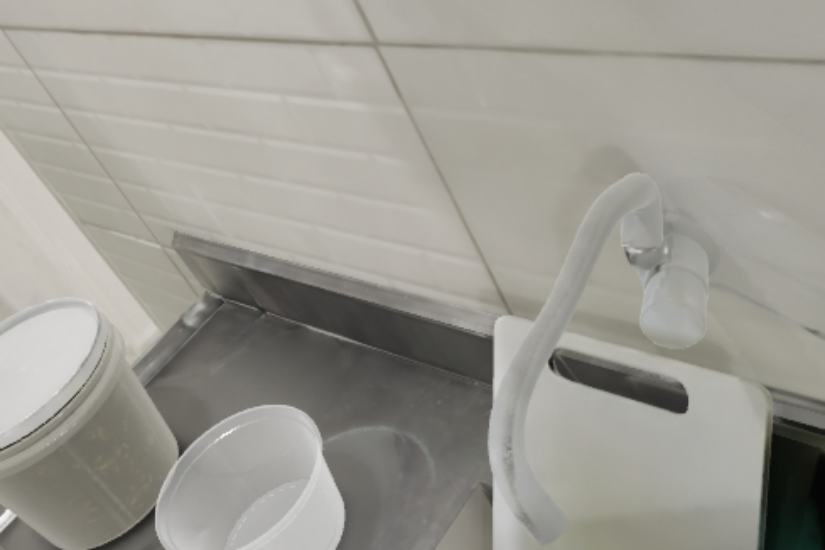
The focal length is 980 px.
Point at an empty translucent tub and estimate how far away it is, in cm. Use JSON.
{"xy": [243, 488], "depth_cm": 94.7}
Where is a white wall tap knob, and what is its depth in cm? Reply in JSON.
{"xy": [677, 321], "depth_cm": 59.5}
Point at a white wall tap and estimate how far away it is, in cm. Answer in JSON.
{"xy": [706, 258], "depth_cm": 64.1}
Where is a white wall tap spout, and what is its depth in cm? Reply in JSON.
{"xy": [508, 412], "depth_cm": 47.0}
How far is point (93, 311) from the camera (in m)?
0.999
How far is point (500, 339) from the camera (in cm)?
82.9
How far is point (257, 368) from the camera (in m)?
1.118
